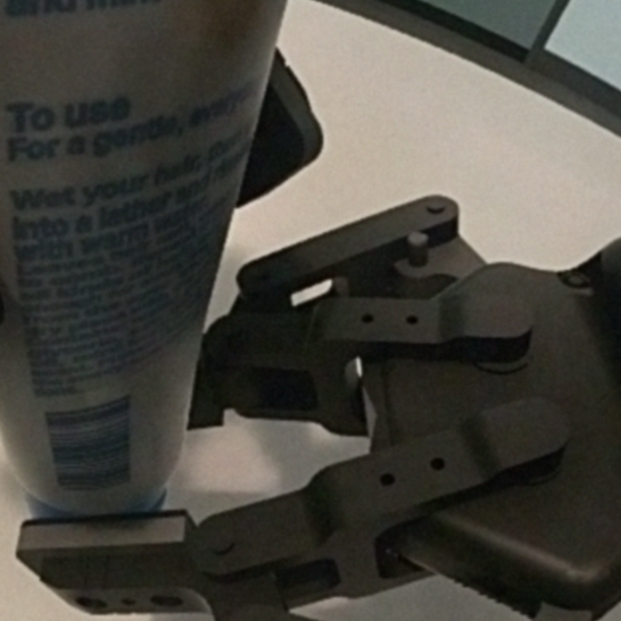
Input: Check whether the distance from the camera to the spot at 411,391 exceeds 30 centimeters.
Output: no
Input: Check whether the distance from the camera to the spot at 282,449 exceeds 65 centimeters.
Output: no
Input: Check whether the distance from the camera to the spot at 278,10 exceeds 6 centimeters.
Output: yes
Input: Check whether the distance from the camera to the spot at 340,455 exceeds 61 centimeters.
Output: no
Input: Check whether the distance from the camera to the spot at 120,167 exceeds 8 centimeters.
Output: no
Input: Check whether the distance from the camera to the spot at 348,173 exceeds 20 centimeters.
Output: yes
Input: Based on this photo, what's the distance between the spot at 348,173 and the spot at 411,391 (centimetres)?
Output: 33.3 centimeters
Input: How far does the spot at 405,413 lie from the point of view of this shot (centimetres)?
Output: 12.1 centimeters
